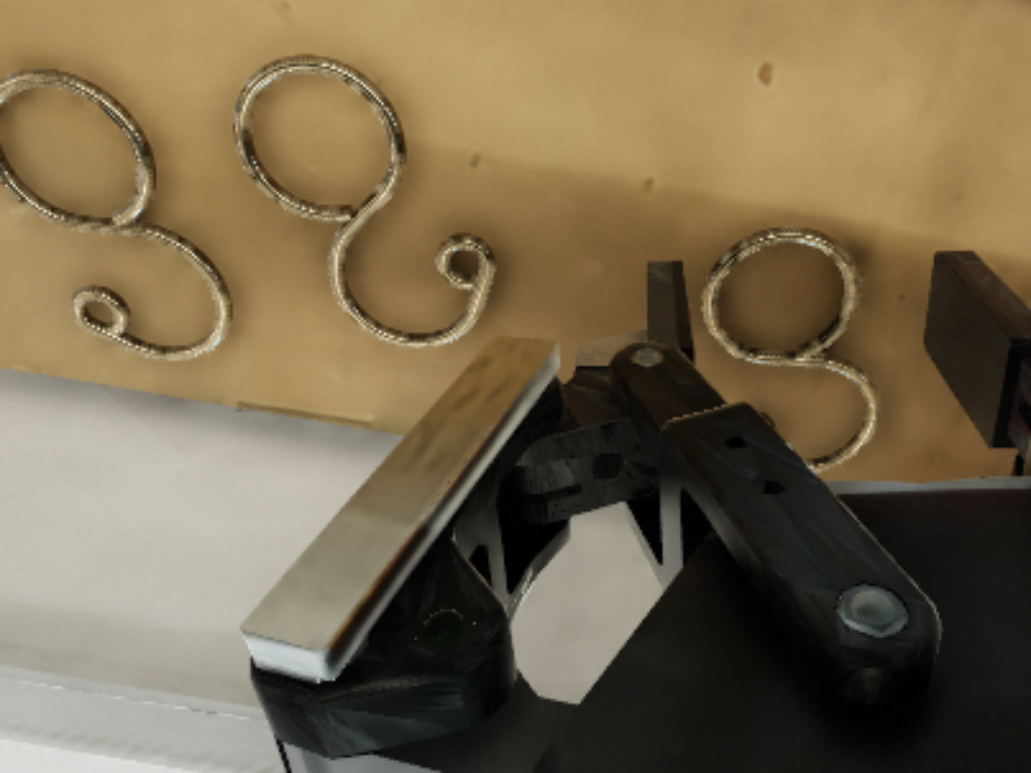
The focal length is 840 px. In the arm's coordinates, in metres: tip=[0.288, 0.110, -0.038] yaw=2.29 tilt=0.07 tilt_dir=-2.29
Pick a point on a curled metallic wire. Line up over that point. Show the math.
Curled metallic wire: at (773, 357)
Spot straight below the gripper: (785, 261)
Error right in the picture ≈ -0.002 m
Error up in the picture ≈ -0.024 m
Picture right, in the arm's axes = (cos(yaw), sin(yaw)) = (cos(2.29), sin(2.29)) = (-0.659, 0.752)
Picture up, in the arm's axes = (-sin(yaw), cos(yaw)) = (-0.752, -0.659)
Move = error right × picture right + error up × picture up = -0.002 × (-0.659, 0.752) + (-0.024) × (-0.752, -0.659) = (0.019, 0.014) m
New position = tip + move = (0.288, 0.110) + (0.019, 0.014) = (0.307, 0.124) m
Length of the move = √(0.019² + 0.014²) = 0.024 m
Lined up before moving (within 0.02 m)? 0.024 ≥ 0.02, so no
